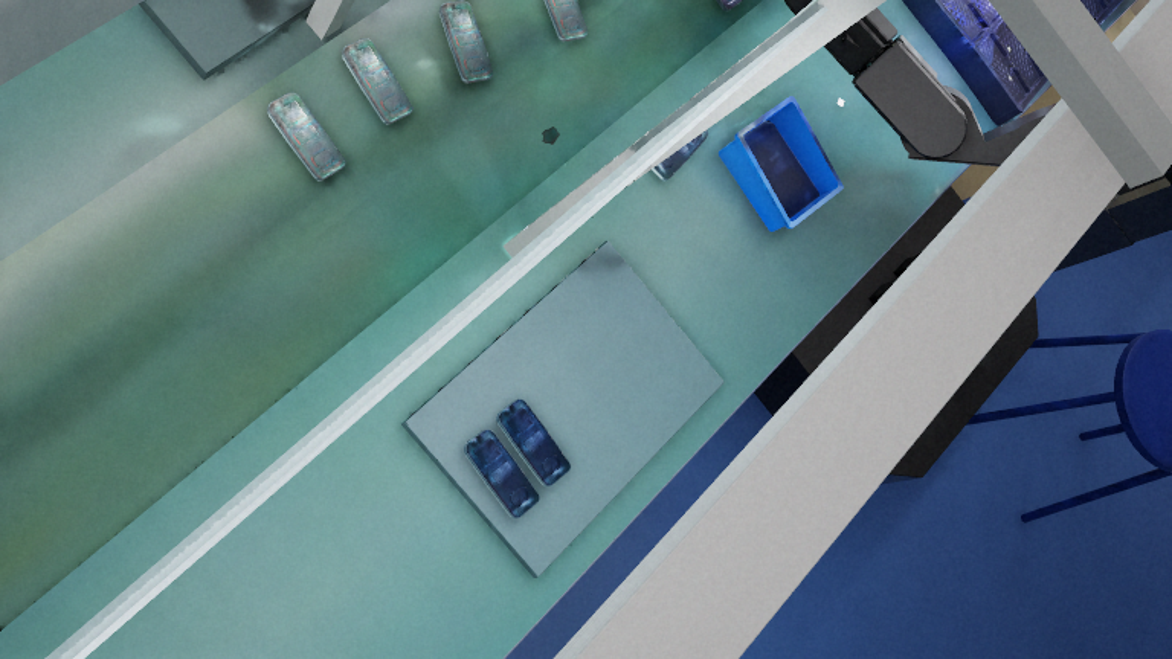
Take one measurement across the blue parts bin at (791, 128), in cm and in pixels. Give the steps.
True span: about 16.1 cm
Edge pixels: (753, 122), (814, 211)
Span in the image = sqrt((814 - 753)^2 + (211 - 122)^2) = 108 px
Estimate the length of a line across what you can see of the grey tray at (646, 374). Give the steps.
True span: about 26.1 cm
Edge pixels: (502, 332), (632, 478)
Span in the image = sqrt((632 - 502)^2 + (478 - 332)^2) = 195 px
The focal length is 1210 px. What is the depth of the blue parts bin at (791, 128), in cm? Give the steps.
Distance from the camera = focal length * true span / span in the image = 1210 * 16.1 / 108 = 180.4 cm
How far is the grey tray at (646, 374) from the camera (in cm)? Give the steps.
Distance from the camera = focal length * true span / span in the image = 1210 * 26.1 / 195 = 162.0 cm
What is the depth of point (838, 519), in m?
0.71
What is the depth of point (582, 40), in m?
1.75
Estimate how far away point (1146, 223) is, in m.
1.92
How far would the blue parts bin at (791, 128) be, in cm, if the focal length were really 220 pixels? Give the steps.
Distance from the camera = focal length * true span / span in the image = 220 * 16.1 / 108 = 32.8 cm
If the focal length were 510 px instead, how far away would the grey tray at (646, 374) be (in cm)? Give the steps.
Distance from the camera = focal length * true span / span in the image = 510 * 26.1 / 195 = 68.3 cm
